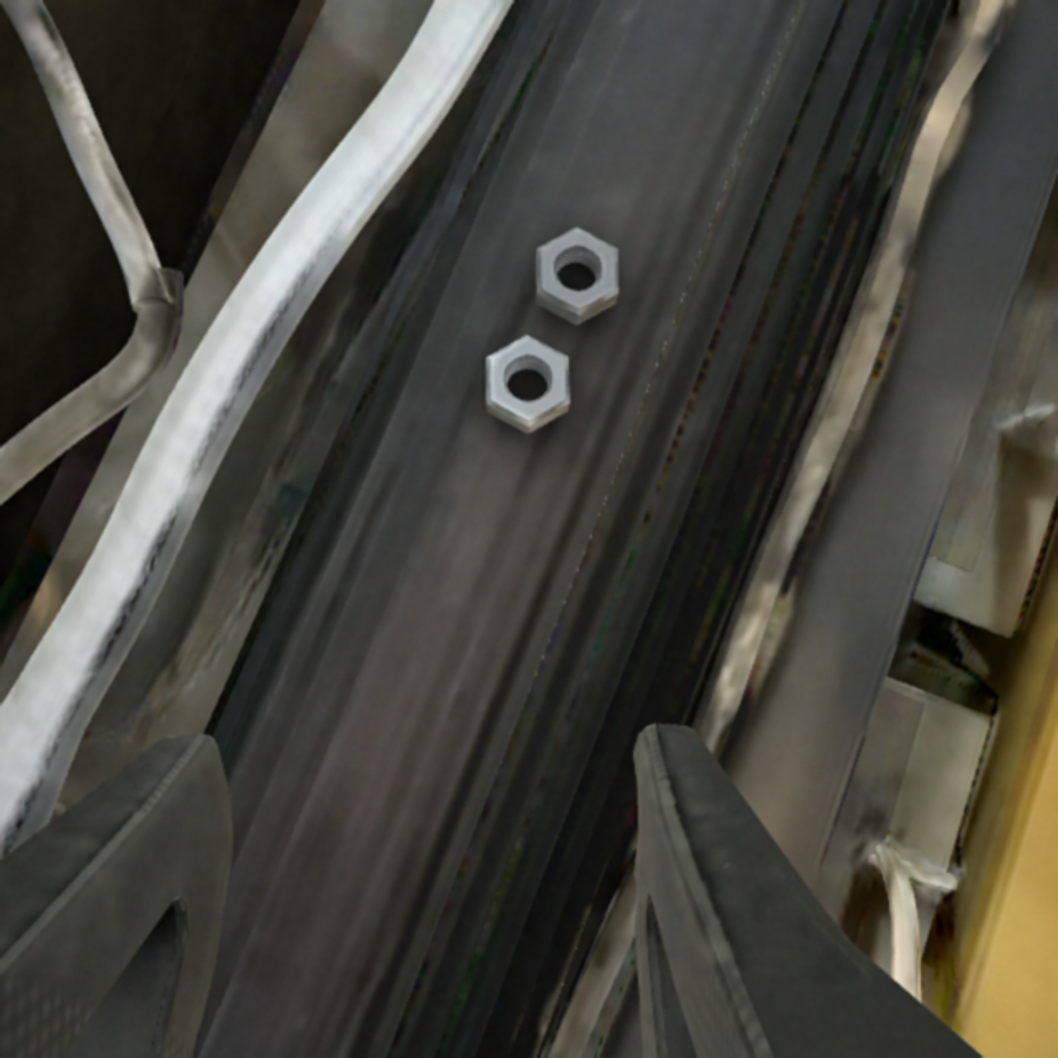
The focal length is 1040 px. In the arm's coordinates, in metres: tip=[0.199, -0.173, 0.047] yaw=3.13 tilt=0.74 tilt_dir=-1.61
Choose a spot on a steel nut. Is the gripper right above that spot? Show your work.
Steel nut: at (524, 415)
Spot straight below the gripper: (467, 739)
Offset right in the picture ≈ 0.012 m
Offset up in the picture ≈ 0.066 m
Picture right, in the arm's axes = (cos(yaw), sin(yaw)) = (cos(3.13), sin(3.13)) = (-1.000, 0.012)
Picture up, in the arm's axes = (-sin(yaw), cos(yaw)) = (-0.012, -1.000)
Move = offset right × picture right + offset up × picture up = 0.012 × (-1.000, 0.012) + 0.066 × (-0.012, -1.000) = (-0.013, -0.066) m
Goal = tip + move = (0.199, -0.173) + (-0.013, -0.066) = (0.186, -0.239) m
Length of the move = √((-0.013)² + (-0.066)²) = 0.067 m
Lined up (within 0.02 m)? 0.067 ≥ 0.02, so no
